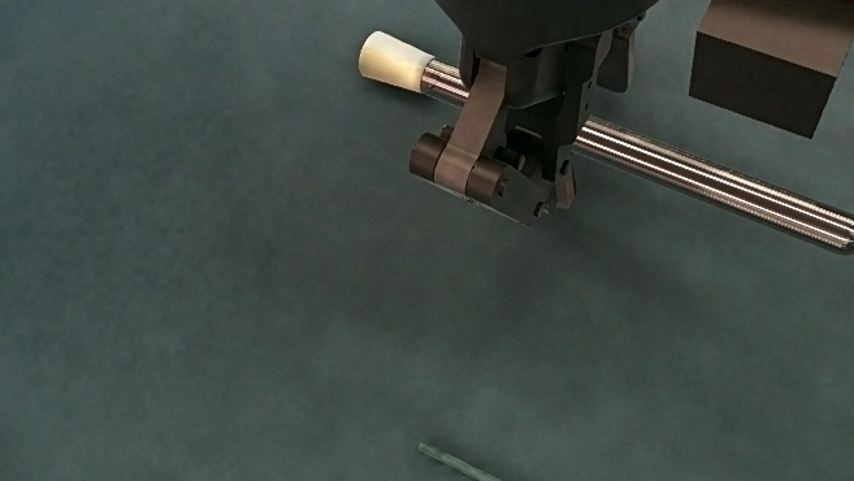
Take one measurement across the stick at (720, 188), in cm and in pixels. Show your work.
Real span ≈ 1.5 cm
Endpoints: (714, 206), (729, 167)
Apparent span = √((729 - 714)² + (206 - 167)²) = 42 px
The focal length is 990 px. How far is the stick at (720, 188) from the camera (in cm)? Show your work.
Depth = focal length · real span / apparent span = 990 · 1.5 / 42 = 35.4 cm
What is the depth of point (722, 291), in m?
0.345
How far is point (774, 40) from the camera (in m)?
0.175
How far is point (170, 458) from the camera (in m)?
0.358
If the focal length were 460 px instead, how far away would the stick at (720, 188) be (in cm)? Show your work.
Depth = focal length · real span / apparent span = 460 · 1.5 / 42 = 16.4 cm
